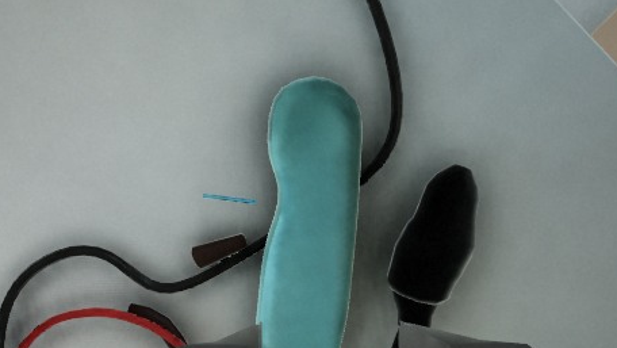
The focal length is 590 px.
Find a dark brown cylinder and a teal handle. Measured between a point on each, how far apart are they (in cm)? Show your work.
Dark brown cylinder: pixel (209, 251), depth: about 17.8 cm
Teal handle: pixel (310, 121), depth: about 15.3 cm
Offset in the image plane: about 4.6 cm
Depth offset = 17.8 - 15.3 = 2.5 cm
Total distance = sqrt(offset in the image plane^2 + depth offset^2) = sqrt(4.6^2 + 2.5^2) = 5.2 cm
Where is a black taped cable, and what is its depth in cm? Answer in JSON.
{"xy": [448, 232], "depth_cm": 15.9}
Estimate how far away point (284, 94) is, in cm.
15.4
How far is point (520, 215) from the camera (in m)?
0.182
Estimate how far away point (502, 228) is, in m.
0.183
